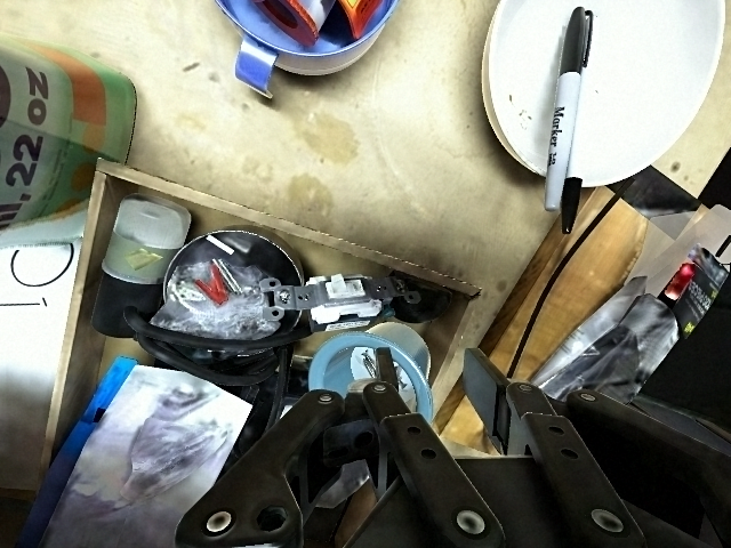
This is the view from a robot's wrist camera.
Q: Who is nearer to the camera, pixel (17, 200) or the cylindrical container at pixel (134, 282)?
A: pixel (17, 200)
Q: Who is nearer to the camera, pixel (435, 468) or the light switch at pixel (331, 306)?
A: pixel (435, 468)
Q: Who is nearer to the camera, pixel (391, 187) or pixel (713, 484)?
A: pixel (713, 484)
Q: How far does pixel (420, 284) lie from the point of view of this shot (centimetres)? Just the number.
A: 24.5
